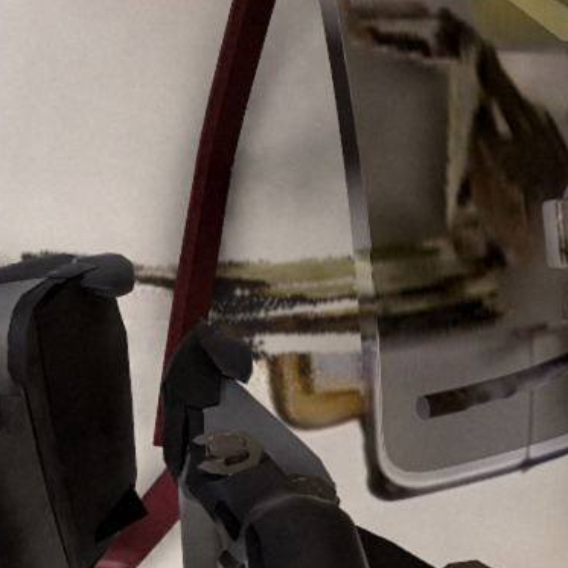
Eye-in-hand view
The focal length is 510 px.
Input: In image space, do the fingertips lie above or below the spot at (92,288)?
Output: Below.
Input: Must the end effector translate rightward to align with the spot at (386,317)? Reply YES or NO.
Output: YES.
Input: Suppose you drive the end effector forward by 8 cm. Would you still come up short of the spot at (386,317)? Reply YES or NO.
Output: NO.
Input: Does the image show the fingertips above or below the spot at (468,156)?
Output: Below.
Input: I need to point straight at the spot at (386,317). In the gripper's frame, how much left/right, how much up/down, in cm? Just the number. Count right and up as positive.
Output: [6.6, -1.1]
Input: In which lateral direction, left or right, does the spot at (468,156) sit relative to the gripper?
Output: right
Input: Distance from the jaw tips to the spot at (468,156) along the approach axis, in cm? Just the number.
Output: 6.0
